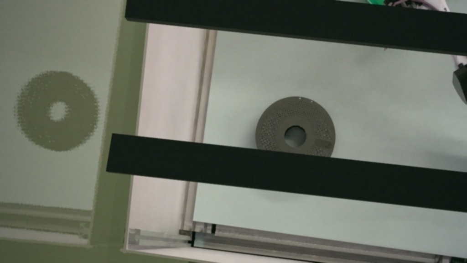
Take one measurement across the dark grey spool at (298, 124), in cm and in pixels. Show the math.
True size ≈ 19.2 cm
Edges: (258, 120), (334, 129)
Size in the image = √((334 − 258)² + (129 − 120)²) = 77 px
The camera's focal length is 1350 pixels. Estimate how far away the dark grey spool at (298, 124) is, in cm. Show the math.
Depth = focal length × true size ÷ size in the image = 1350 × 19.2 ÷ 77 = 336.6 cm
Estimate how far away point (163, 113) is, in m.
2.865
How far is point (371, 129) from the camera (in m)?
3.434
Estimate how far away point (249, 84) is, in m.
3.463
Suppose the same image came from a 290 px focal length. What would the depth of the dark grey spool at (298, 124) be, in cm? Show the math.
Depth = focal length × true size ÷ size in the image = 290 × 19.2 ÷ 77 = 72.3 cm
